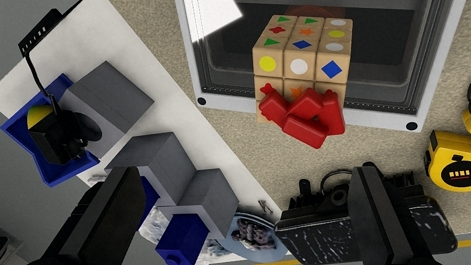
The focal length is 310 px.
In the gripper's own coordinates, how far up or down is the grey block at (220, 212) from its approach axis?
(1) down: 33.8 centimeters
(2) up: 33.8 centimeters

(1) down: 33.8 centimeters

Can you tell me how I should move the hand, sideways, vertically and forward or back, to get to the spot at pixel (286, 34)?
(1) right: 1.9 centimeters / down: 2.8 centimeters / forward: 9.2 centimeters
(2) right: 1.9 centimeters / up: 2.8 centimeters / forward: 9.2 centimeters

(2) right: 1.9 centimeters / up: 2.8 centimeters / forward: 9.2 centimeters

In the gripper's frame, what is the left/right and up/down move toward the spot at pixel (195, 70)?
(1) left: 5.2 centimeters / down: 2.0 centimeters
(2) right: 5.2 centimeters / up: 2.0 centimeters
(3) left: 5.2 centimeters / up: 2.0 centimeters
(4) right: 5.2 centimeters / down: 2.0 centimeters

(1) left: 5.2 centimeters / down: 2.0 centimeters

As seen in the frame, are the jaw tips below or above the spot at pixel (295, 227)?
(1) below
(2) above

(2) above

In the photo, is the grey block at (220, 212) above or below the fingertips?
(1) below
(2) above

(1) below

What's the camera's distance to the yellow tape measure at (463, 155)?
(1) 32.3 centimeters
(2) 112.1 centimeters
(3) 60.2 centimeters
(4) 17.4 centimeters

(1) 32.3 centimeters

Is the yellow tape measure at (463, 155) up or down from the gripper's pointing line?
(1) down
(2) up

(1) down

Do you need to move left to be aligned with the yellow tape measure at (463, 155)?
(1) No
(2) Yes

(1) No

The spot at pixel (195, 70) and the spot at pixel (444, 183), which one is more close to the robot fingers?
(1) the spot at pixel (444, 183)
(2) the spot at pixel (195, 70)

(2) the spot at pixel (195, 70)

